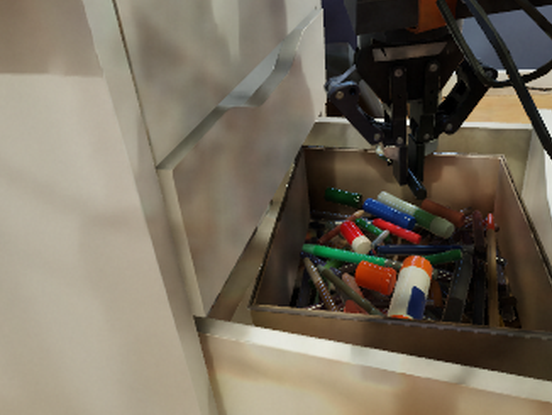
**Looking at this photo, what's the depth of the point at (92, 82), in inches?**
approximately 7.7 inches

**In terms of distance to the camera, which is greater: the point at (70, 258) or the point at (264, 112)?**
the point at (264, 112)

**How far away from the viewer does the point at (391, 331) sit, in inches?**
approximately 11.9 inches

**i need the depth for the point at (226, 258)
Report lengths in inches.**
approximately 12.3 inches

**If I'm looking through this camera, how far away is the point at (353, 261), in inches?**
approximately 16.8 inches

**What depth does the camera see the point at (58, 132) at, in inches?**
approximately 8.5 inches

**How far would I have to move to get from the point at (70, 258) to the point at (353, 261) in a straight line, in inches?**
approximately 9.4 inches

**Say how far the point at (58, 132) is from the point at (391, 331). Report lengths in inches.**
approximately 8.6 inches

